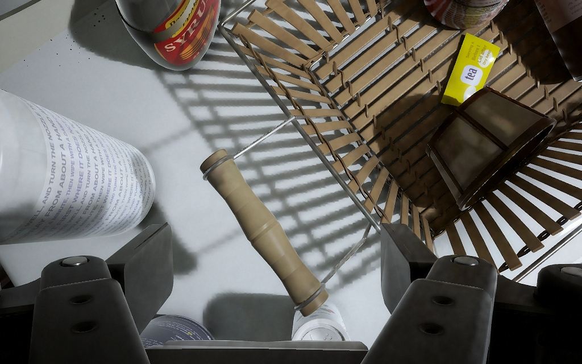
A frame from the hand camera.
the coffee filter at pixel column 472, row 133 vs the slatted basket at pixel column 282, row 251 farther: the coffee filter
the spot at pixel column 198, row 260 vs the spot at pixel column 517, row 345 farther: the spot at pixel column 198, row 260
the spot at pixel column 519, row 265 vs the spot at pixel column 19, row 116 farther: the spot at pixel column 519, row 265
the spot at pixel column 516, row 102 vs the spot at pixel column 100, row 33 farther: the spot at pixel column 100, row 33
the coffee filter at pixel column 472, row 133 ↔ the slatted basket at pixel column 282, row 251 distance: 16.2 centimeters
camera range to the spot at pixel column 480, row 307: 6.1 centimeters
